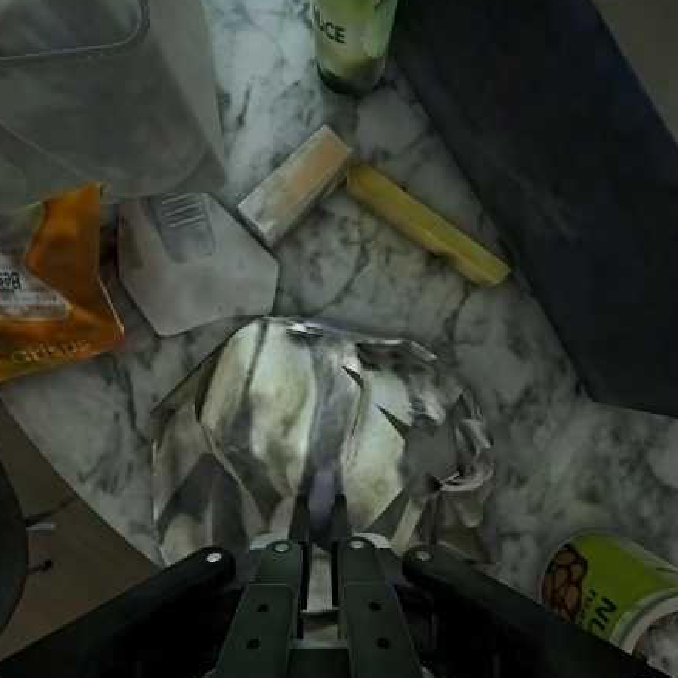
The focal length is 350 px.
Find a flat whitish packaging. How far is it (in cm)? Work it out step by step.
Pixel: (192, 235)
Endpoints: (119, 268), (273, 257)
Size in pixels = √((273 − 119)² + (268 − 257)²) = 154 px
Physical size ≈ 10.0 cm
Depth = focal length × physical size / size in pixels = 350 × 10.0 / 154 = 22.7 cm
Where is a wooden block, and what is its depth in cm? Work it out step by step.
Pixel: (292, 204)
Endpoints: (251, 229), (344, 142)
Size in pixels = √((344 − 251)² + (229 − 142)²) = 127 px
Physical size ≈ 7.8 cm
Depth = focal length × physical size / size in pixels = 350 × 7.8 / 127 = 21.5 cm
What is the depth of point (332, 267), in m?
0.241
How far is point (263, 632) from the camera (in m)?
0.068
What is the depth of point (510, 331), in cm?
24.0
